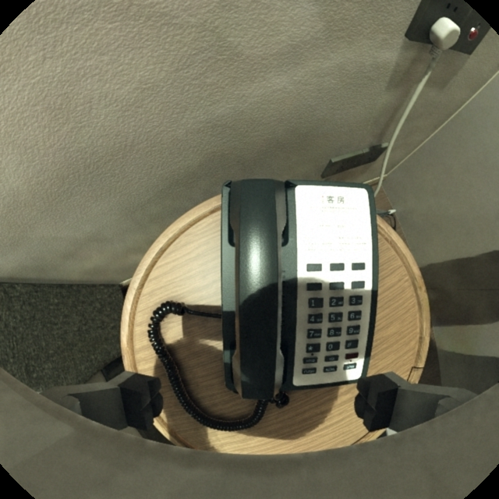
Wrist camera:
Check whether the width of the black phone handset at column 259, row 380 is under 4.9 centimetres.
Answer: Yes
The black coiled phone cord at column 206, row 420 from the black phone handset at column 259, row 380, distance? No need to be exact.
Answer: 12 centimetres
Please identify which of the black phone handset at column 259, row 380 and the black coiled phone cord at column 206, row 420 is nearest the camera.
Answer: The black phone handset
